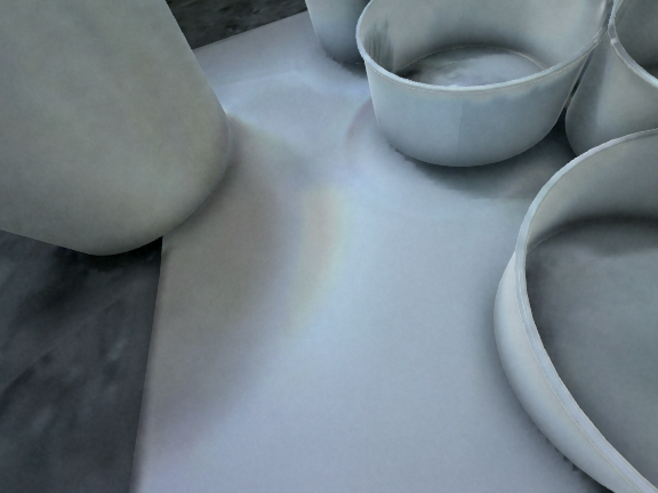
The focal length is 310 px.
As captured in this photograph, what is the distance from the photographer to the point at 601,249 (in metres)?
0.04

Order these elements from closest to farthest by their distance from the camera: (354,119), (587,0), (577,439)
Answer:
(577,439) < (587,0) < (354,119)

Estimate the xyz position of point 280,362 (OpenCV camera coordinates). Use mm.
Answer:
(-7, 19, 52)

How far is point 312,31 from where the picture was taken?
9.7 cm

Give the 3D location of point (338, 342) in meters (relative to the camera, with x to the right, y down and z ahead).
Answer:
(0.002, 0.016, 0.051)

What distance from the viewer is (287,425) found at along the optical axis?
0.05m

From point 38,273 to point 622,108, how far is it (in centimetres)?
12.0

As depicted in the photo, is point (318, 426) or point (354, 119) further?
point (354, 119)

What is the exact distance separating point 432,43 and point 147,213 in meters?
0.08

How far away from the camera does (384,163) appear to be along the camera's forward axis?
0.07m

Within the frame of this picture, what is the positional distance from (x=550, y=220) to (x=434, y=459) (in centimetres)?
3.8

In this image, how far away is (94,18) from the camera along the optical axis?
0.148 ft

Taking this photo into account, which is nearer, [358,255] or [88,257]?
[358,255]

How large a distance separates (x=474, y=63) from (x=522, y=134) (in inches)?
1.19

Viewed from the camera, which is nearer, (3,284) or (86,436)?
(86,436)

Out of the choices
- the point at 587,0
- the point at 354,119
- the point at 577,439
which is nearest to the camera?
the point at 577,439

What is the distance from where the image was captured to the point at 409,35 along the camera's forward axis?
72 mm

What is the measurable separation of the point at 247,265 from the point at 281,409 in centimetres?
2.7

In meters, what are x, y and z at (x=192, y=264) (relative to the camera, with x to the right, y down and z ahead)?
(-0.027, 0.004, 0.067)

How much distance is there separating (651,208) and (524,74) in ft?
0.13

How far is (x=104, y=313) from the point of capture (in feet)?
0.23

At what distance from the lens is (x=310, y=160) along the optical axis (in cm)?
7.2

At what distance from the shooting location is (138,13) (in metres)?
0.05
